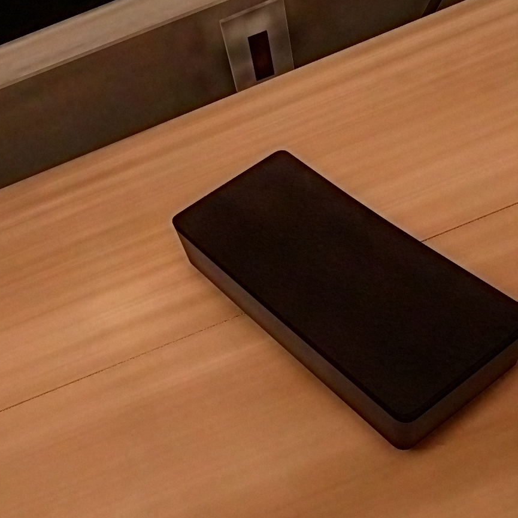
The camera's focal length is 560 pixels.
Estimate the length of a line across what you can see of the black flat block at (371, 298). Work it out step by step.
Physical size ~ 12.1 cm
Endpoints: (235, 176), (478, 394)
Apparent size = sqrt((478 - 235)**2 + (394 - 176)**2) = 326 px
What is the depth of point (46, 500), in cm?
19.7
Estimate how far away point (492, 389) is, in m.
0.181
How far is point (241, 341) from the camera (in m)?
0.216
